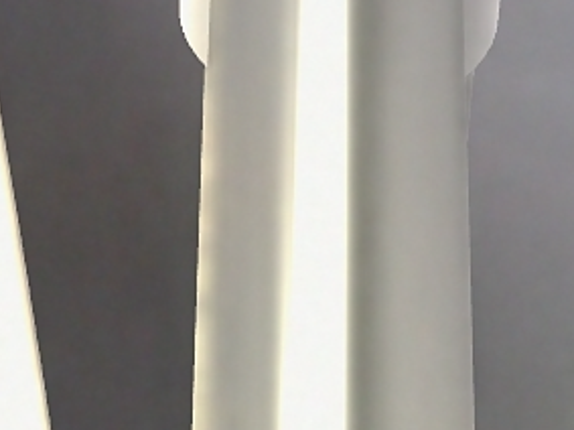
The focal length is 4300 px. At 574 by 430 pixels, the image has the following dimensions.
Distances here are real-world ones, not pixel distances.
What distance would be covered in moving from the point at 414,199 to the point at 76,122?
2.049 ft

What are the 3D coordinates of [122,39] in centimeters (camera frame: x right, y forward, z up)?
(-3.5, 90.7, 3.7)

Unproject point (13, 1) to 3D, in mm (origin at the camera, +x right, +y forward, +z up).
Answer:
(-57, 901, 45)

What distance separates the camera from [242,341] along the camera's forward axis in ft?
0.963

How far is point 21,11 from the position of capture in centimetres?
90.3

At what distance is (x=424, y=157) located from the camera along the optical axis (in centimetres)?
30.7

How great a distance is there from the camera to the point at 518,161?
3.031 feet

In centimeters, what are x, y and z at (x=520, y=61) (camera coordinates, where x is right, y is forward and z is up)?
(4.9, 90.4, 3.2)

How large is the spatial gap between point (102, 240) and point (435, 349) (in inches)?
25.88

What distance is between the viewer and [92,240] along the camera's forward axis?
0.949 metres

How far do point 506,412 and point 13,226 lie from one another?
272mm

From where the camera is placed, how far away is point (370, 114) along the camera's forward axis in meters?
0.307

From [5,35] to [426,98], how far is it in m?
0.602

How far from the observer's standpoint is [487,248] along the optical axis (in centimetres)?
94.3

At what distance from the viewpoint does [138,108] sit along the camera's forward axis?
3.020 ft

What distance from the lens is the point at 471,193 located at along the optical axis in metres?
0.932
